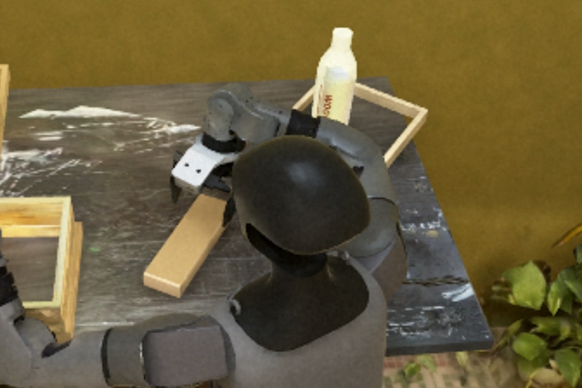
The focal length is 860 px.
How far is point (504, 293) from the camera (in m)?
2.06
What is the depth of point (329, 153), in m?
0.83
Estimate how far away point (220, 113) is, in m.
1.17
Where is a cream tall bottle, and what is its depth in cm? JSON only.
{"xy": [338, 73], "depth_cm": 137.0}
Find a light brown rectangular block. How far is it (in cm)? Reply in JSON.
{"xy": [210, 213], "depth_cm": 135.8}
